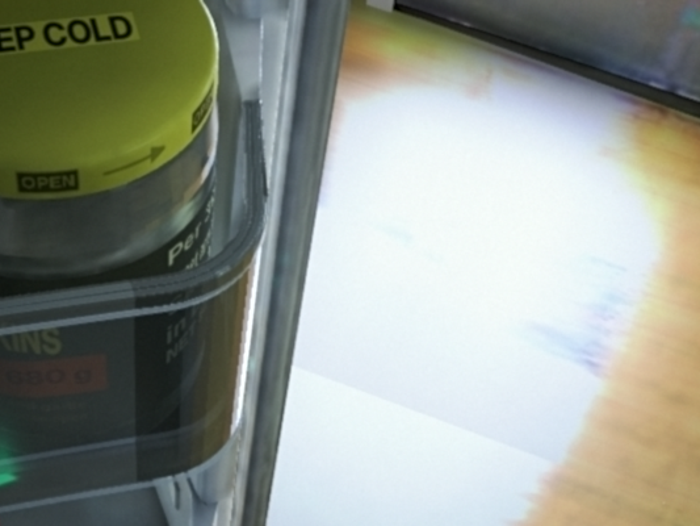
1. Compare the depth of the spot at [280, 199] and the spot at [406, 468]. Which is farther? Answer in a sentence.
The spot at [406, 468] is more distant.
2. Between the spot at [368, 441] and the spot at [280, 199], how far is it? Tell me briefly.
approx 1.7 m
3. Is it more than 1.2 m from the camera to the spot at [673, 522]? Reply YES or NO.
YES
